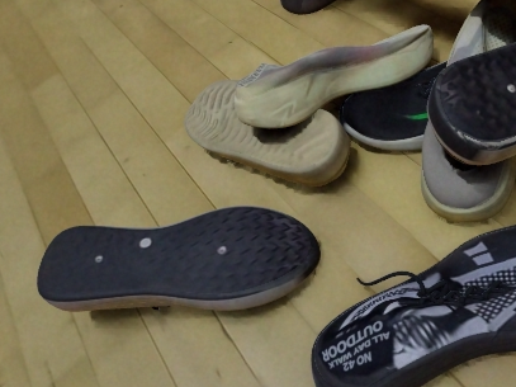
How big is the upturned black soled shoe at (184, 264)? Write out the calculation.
Actual span ≈ 26.4 cm
Endpoints: (36, 283), (319, 247)
Apparent span = √((319 − 36)² + (283 − 247)²) = 285 px
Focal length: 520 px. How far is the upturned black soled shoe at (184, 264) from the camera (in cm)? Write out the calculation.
Distance from the camera = focal length × actual span / apparent span = 520 × 26.4 / 285 = 48.2 cm
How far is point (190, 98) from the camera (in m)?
0.723
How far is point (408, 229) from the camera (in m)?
0.493
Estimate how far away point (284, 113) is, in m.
0.514
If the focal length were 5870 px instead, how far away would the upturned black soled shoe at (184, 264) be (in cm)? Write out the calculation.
Distance from the camera = focal length × actual span / apparent span = 5870 × 26.4 / 285 = 543.7 cm
